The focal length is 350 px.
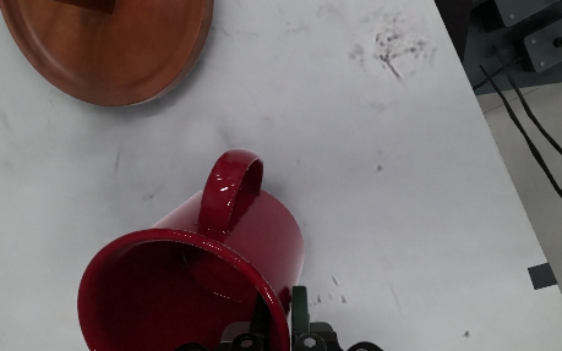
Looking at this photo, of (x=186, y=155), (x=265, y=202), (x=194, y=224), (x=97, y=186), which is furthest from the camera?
(x=97, y=186)

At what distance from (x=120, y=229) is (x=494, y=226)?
286mm

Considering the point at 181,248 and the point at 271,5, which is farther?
the point at 181,248

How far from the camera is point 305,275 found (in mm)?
272

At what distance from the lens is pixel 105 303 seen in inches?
6.81

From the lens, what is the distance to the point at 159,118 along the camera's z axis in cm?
26.1

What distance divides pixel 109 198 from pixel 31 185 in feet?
0.239

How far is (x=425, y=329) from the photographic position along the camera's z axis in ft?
0.863

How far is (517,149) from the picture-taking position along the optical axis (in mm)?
715

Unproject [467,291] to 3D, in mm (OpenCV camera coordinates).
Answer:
(136, 85, 248)

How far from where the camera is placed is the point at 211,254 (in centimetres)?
24.1

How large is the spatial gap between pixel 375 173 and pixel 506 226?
3.73 inches

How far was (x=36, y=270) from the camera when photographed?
0.328 m

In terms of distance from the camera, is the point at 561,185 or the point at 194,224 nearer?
the point at 194,224

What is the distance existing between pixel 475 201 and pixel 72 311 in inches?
14.13

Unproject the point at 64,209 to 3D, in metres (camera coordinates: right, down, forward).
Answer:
(-0.183, 0.029, 0.302)

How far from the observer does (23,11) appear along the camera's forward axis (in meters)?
0.241

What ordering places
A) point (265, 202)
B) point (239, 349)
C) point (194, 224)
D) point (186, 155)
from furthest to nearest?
point (186, 155) → point (265, 202) → point (194, 224) → point (239, 349)

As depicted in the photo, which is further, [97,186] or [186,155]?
[97,186]

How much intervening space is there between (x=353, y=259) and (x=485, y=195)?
0.333 feet

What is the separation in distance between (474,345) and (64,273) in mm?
351

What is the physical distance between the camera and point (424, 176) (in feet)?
0.763

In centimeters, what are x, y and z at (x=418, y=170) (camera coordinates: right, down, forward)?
(9.3, -0.3, 23.2)
